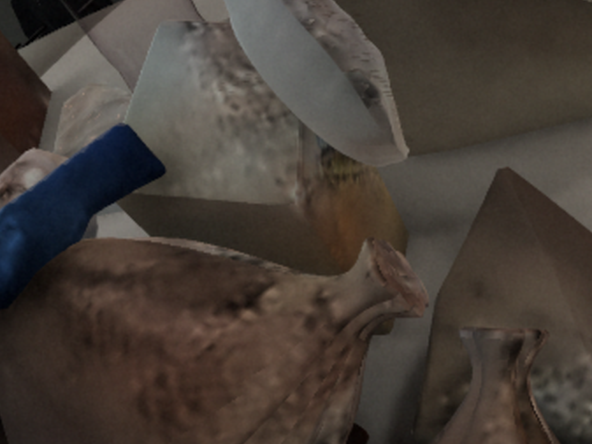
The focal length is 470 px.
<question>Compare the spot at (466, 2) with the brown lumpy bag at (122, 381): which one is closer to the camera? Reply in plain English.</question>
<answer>From the camera's viewpoint, the closer of the spot at (466, 2) and the brown lumpy bag at (122, 381) is the brown lumpy bag at (122, 381).</answer>
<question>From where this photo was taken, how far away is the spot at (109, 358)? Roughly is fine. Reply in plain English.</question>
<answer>The distance from the camera to the spot at (109, 358) is 4 in.</answer>
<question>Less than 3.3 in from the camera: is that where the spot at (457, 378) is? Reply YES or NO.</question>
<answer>NO</answer>
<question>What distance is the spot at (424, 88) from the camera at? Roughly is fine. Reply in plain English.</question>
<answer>Seen from the camera, the spot at (424, 88) lies at a depth of 8 in.</answer>
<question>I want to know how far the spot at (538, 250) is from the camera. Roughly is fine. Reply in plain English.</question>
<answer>Relative to the camera, the spot at (538, 250) sits at a depth of 5 in.</answer>
